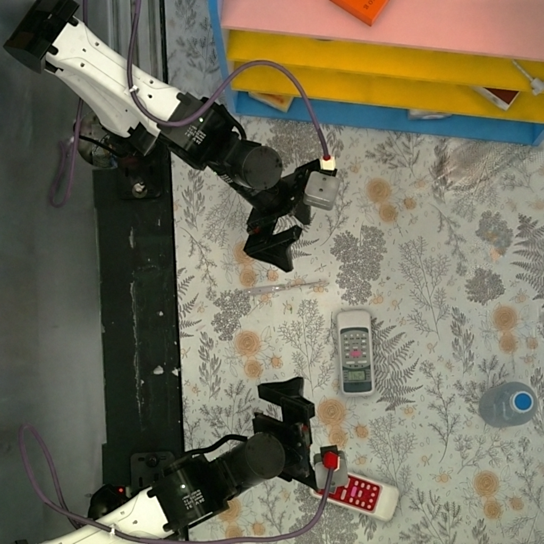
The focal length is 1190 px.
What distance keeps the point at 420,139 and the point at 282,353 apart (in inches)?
16.38

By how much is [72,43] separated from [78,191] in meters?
0.44

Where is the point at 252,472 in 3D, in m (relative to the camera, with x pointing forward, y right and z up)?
(1.472, -0.025, -0.249)

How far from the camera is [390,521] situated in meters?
1.85

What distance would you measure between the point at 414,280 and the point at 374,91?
0.31 meters

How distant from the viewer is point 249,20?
1.55m

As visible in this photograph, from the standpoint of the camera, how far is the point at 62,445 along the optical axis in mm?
1880

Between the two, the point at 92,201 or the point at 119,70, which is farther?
the point at 92,201

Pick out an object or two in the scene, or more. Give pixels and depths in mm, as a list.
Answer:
- translucent screwdriver (261, 291): 1894 mm
- white remote control (362, 380): 1865 mm

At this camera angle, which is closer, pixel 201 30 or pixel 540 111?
pixel 540 111

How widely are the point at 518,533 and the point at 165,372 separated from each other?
0.61 meters

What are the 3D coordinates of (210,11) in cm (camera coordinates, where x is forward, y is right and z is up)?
(150.9, -7.9, 33.1)

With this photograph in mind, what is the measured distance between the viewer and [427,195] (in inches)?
75.83

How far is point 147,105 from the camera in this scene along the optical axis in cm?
155.8

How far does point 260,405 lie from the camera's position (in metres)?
1.88

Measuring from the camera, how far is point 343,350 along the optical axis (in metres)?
1.87

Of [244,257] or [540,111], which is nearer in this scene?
[540,111]

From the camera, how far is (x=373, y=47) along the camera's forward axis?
5.506 feet
